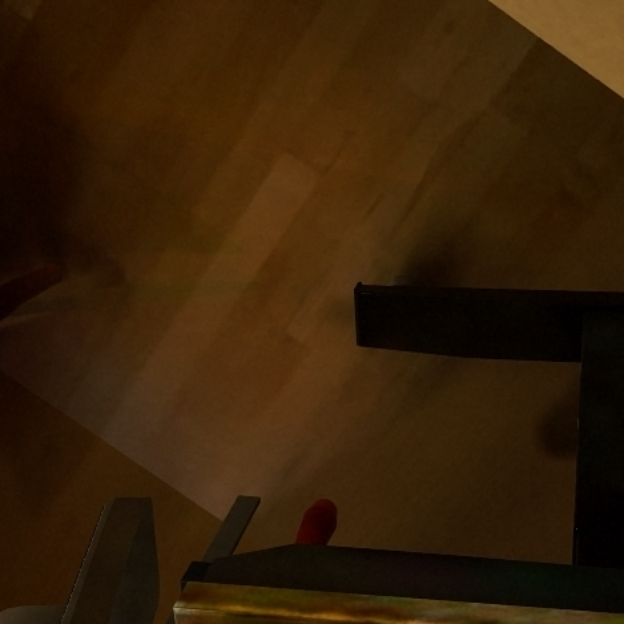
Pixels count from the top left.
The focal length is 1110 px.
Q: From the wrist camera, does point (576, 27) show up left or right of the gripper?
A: right
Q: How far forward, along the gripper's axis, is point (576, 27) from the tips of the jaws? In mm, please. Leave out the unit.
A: 369
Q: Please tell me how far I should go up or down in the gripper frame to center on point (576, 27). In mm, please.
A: up by 32
